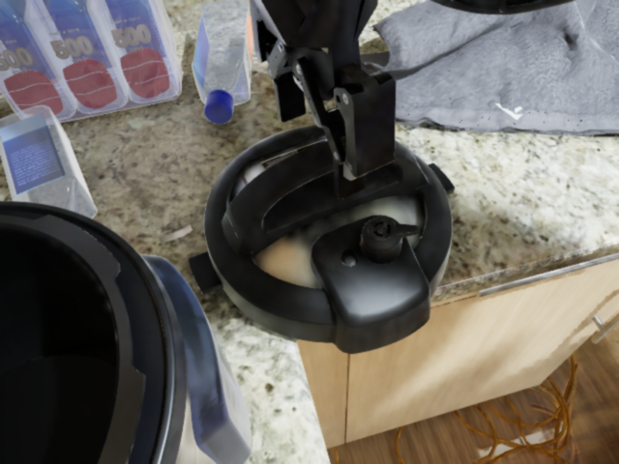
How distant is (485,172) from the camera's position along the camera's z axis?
20.07 inches

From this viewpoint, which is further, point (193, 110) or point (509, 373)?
point (509, 373)

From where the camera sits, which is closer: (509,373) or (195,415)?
(195,415)

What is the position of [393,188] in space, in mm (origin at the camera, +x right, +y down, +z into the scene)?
(72, -37, 428)

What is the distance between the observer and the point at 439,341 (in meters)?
0.69

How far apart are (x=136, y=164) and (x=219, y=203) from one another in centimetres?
15.7

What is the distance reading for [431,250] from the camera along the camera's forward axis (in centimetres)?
40.5

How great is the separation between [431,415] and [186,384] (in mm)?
975

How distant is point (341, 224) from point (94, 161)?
305 mm

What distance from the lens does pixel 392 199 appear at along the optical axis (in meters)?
0.43

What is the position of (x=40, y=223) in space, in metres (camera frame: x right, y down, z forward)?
(-0.133, -0.004, 0.245)

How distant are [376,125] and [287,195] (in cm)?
15.9

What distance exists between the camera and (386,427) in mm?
1054

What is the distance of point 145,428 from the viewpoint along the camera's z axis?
0.652 feet

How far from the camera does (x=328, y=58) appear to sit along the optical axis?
0.27 metres

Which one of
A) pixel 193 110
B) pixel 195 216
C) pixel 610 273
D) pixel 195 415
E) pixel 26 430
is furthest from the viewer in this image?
pixel 610 273

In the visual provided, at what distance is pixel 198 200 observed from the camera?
0.51 metres
